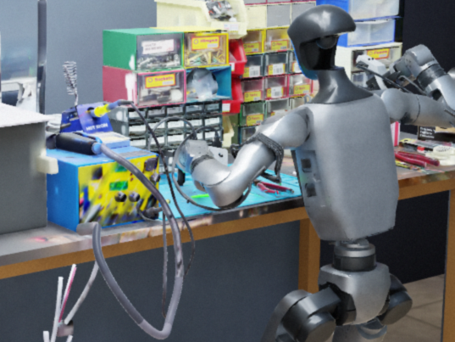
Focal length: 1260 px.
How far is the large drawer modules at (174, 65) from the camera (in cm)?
292.4
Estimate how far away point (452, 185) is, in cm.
319.2
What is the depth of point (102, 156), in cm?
249.2
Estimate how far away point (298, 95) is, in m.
3.304
